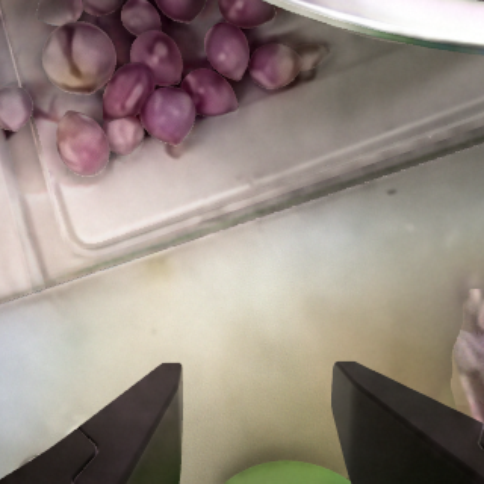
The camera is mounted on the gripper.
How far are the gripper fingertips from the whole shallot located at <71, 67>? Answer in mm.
It's 191 millimeters.
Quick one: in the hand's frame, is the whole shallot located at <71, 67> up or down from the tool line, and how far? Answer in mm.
It's 73 millimeters up in the gripper's frame.
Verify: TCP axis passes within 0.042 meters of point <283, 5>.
no
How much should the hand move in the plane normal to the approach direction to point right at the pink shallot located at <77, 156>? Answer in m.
Shift 0.067 meters left and 0.034 meters up.
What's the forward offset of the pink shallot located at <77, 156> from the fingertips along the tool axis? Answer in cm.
That'd be 14.8 centimeters.
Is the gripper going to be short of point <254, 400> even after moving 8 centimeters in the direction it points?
yes
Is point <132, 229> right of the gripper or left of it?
Hmm, left.
